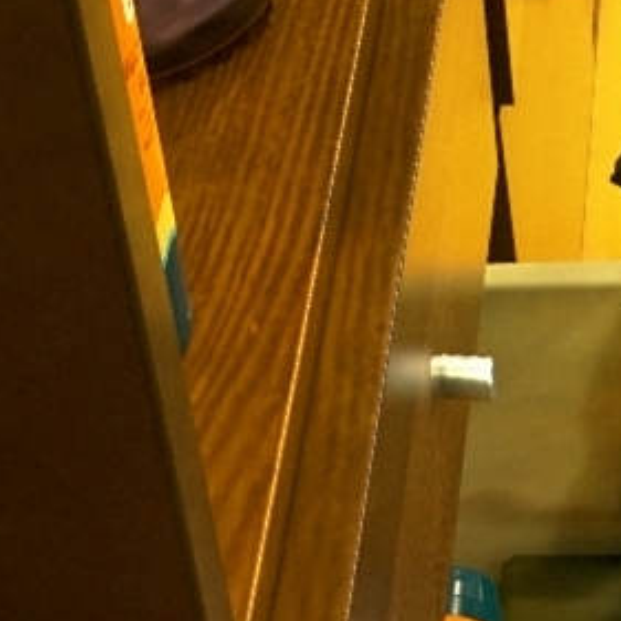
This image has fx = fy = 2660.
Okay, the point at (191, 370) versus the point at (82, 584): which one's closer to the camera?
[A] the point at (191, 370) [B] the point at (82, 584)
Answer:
[B]
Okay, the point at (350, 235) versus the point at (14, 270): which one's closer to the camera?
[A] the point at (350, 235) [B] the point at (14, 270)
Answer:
[B]
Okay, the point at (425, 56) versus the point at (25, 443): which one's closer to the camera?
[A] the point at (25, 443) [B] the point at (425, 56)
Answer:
[A]
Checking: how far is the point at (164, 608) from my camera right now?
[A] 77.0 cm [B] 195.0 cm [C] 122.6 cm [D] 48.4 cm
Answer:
[D]
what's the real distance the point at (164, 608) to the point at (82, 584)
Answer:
1.6 cm
